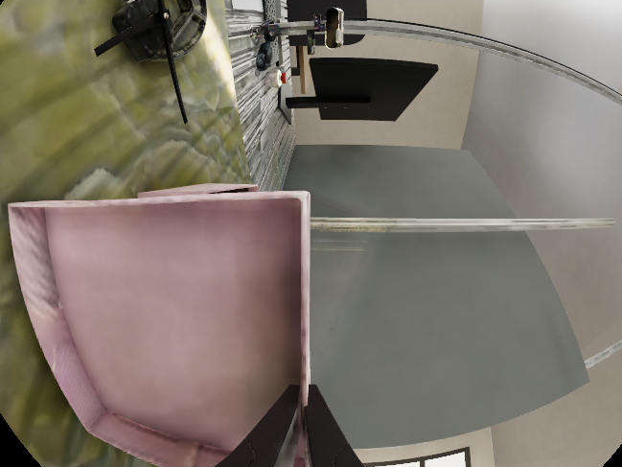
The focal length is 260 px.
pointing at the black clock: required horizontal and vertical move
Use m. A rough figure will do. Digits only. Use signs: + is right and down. (-0.13, -0.21)
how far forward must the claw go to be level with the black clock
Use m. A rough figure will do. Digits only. 0.08
